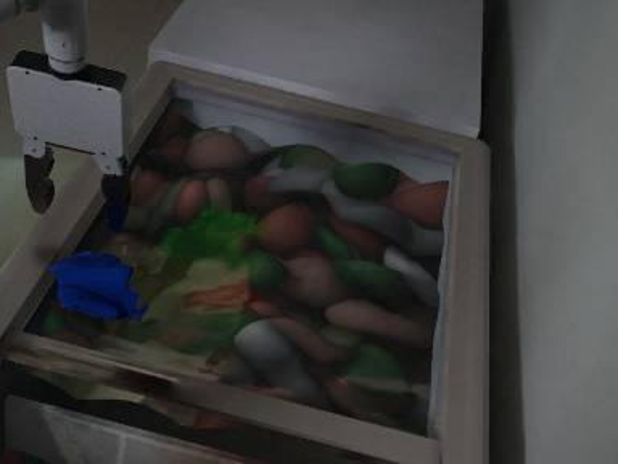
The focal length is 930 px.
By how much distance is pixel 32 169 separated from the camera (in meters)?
1.33

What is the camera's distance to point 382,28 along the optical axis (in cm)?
242.4

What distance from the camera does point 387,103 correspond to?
82.03 inches

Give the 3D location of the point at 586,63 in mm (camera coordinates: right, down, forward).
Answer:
(485, -294, 1626)

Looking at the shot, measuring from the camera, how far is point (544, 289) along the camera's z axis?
151.4cm

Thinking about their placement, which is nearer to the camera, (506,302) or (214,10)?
(506,302)

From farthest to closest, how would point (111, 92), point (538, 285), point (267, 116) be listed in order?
1. point (267, 116)
2. point (538, 285)
3. point (111, 92)

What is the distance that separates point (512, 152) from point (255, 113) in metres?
0.61

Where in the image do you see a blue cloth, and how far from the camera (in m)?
(98, 295), 1.399 m

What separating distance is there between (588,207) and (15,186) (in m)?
2.14

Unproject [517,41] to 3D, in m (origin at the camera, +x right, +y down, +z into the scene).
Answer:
(0.563, -0.515, 2.512)

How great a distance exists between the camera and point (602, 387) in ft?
3.65

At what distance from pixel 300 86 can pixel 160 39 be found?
0.35 m

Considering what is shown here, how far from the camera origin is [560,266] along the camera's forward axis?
1449 mm

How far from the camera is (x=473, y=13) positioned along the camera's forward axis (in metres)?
2.63

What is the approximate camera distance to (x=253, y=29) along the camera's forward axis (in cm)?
226.6

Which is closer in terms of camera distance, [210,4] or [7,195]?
[210,4]

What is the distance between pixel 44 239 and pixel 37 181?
173 mm
